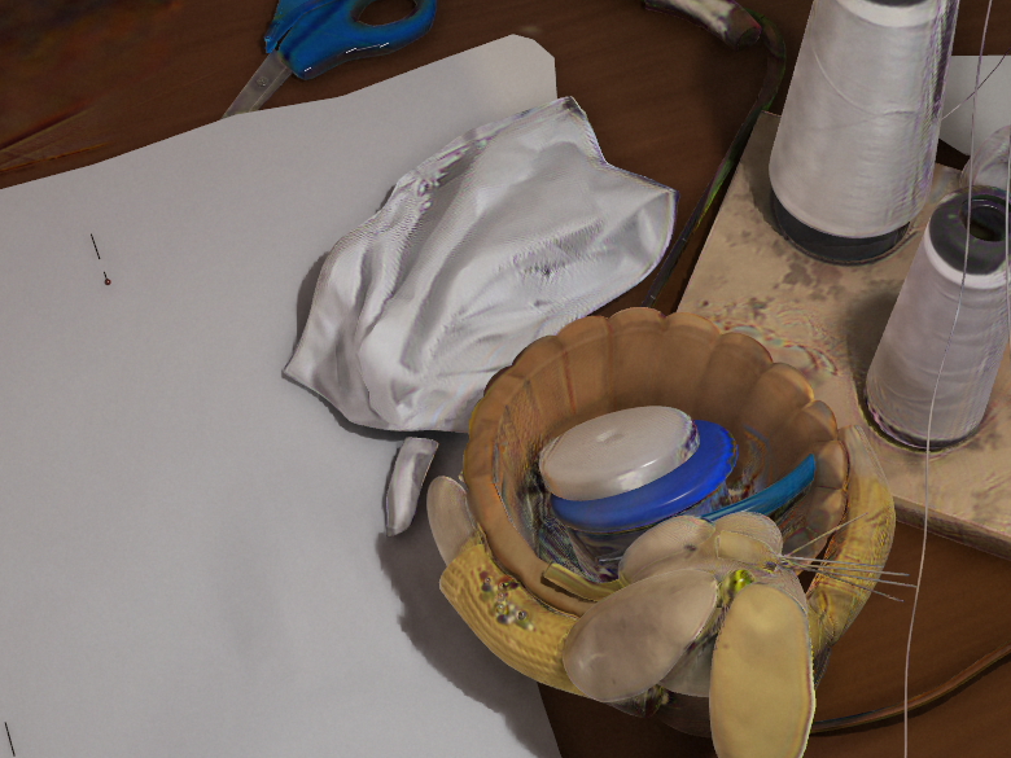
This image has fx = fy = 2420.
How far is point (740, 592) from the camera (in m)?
0.831
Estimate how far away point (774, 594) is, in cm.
82.7
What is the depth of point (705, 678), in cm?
84.7
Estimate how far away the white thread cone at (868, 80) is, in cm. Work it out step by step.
Physical span ≈ 6.2 cm
Opposite edges: (794, 66), (944, 96)
Span in pixels = sqrt((944 - 794)^2 + (96 - 66)^2) = 153 px
Depth = focal length * physical span / span in pixels = 2420 * 6.2 / 153 = 98.1 cm
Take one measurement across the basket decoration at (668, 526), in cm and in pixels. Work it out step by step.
Physical span ≈ 16.4 cm
Opposite edges: (478, 400), (838, 640)
Span in pixels = sqrt((838 - 478)^2 + (640 - 400)^2) = 433 px
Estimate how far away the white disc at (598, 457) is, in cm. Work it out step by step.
Physical span ≈ 6.3 cm
Opposite edges: (541, 477), (695, 426)
Span in pixels = sqrt((695 - 541)^2 + (477 - 426)^2) = 162 px
Depth = focal length * physical span / span in pixels = 2420 * 6.3 / 162 = 94.1 cm
